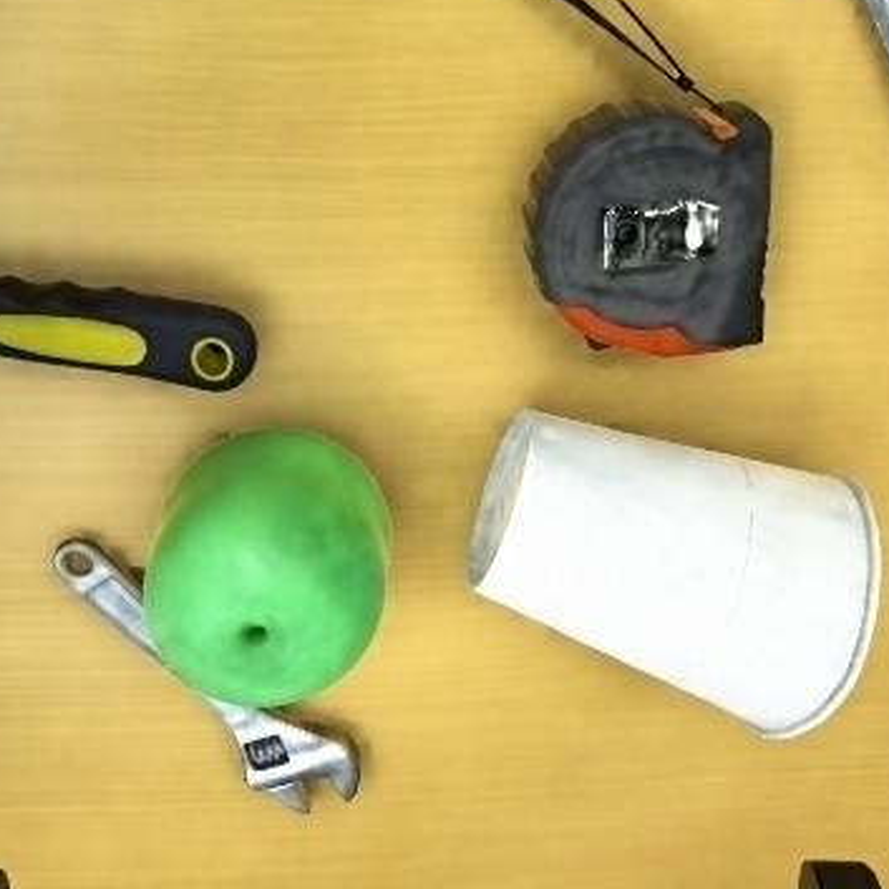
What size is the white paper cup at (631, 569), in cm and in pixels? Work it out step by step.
Real size ≈ 13.0 cm
Endpoints: (471, 538), (875, 618)
Size in pixels = √((875 - 471)² + (618 - 538)²) = 412 px
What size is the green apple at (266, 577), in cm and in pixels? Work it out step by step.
Real size ≈ 8.7 cm
Endpoints: (235, 704), (304, 430)
Size in pixels = √((304 - 235)² + (704 - 430)²) = 283 px
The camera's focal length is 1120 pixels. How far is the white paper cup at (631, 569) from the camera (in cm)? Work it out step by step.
Depth = focal length × real size / size in pixels = 1120 × 13.0 / 412 = 35.3 cm
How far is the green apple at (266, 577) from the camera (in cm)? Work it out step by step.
Depth = focal length × real size / size in pixels = 1120 × 8.7 / 283 = 34.4 cm
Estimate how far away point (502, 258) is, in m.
0.36
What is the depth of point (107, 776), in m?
0.44
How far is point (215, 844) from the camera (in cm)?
45.6
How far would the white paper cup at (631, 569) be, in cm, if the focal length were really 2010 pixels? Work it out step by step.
Depth = focal length × real size / size in pixels = 2010 × 13.0 / 412 = 63.4 cm
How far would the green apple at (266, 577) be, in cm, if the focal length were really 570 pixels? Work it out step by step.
Depth = focal length × real size / size in pixels = 570 × 8.7 / 283 = 17.5 cm
